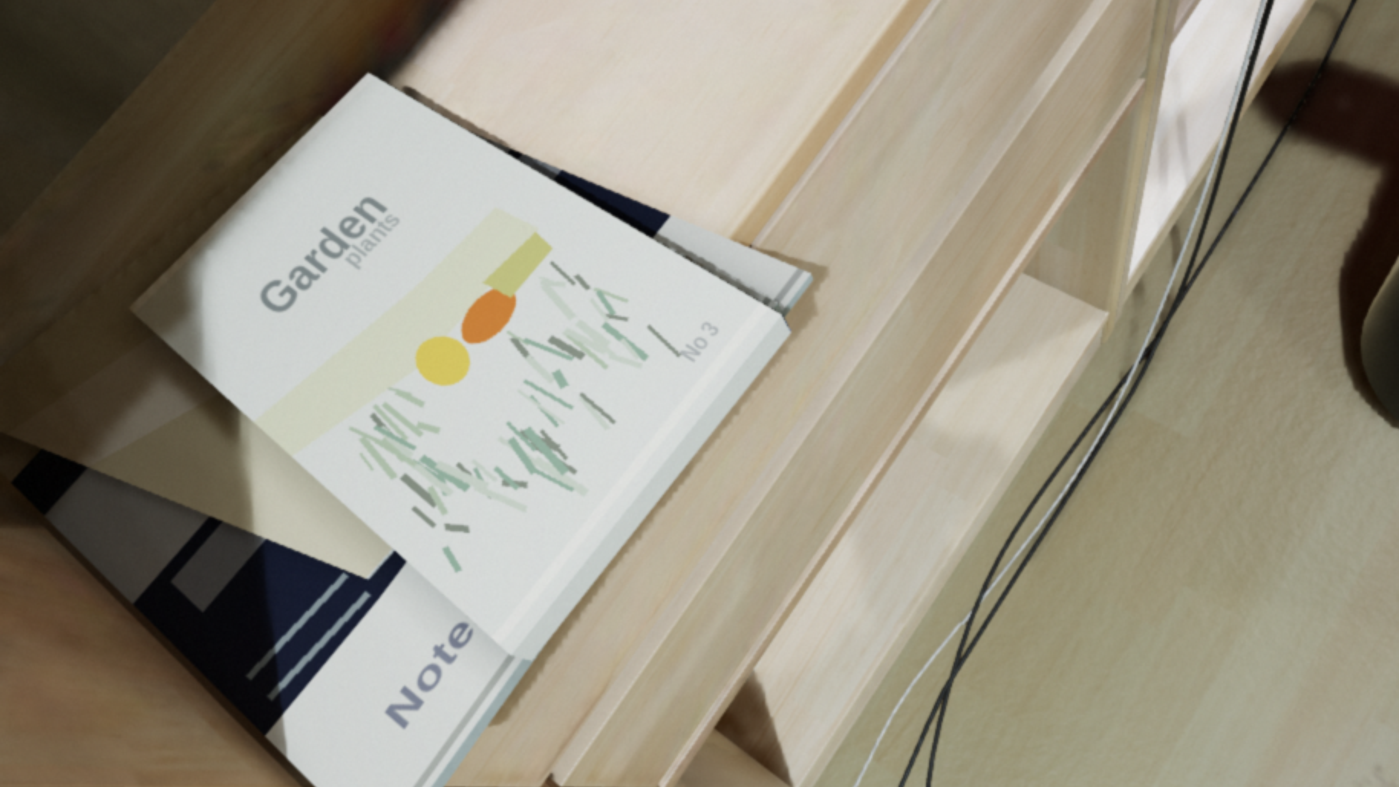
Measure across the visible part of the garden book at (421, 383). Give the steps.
True size ≈ 12.6 cm
Endpoints: (327, 488), (587, 200)
Apparent size = √((587 - 327)² + (488 - 200)²) = 388 px
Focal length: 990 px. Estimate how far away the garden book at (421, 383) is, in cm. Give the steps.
Depth = focal length · true size / apparent size = 990 · 12.6 / 388 = 32.1 cm
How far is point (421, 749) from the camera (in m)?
0.30
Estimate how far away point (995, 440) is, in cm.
102.0
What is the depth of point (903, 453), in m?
1.04
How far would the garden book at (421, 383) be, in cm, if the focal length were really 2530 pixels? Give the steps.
Depth = focal length · true size / apparent size = 2530 · 12.6 / 388 = 82.2 cm
